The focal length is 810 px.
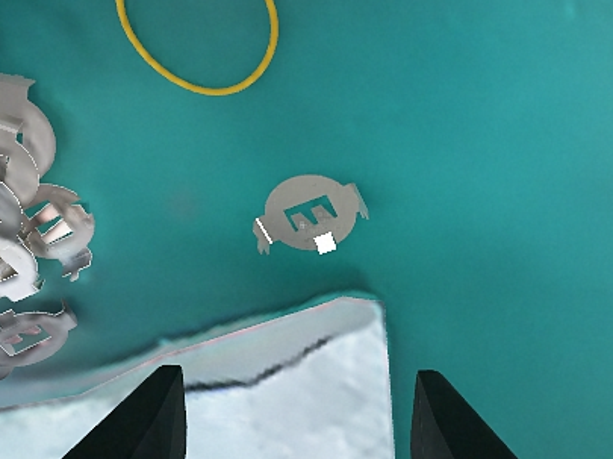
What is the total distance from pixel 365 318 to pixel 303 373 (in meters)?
0.018

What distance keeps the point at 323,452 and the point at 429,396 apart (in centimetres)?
5.7

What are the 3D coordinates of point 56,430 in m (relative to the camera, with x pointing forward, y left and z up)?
(0.148, 0.045, -0.036)

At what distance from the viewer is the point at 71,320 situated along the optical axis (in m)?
0.172

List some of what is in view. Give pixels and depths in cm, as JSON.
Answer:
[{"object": "yellow rubber band", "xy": [274, 20], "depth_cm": 13.3}]

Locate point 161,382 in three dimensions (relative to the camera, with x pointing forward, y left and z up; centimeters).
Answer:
(10.4, 1.9, -2.0)

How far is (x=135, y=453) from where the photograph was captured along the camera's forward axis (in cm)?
8.6

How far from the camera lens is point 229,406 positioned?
14.4 cm

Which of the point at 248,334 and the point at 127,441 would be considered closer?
the point at 127,441

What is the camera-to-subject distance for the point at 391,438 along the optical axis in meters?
0.176

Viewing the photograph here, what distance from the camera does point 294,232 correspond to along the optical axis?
16.0 cm

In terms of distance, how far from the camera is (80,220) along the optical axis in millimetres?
160

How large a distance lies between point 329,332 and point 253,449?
0.027 metres

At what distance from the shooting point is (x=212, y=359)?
155 mm

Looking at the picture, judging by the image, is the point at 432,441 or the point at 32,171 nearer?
the point at 432,441

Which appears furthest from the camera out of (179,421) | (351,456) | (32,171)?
(351,456)

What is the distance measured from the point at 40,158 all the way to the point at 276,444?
6.6 centimetres

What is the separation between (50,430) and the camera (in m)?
0.148
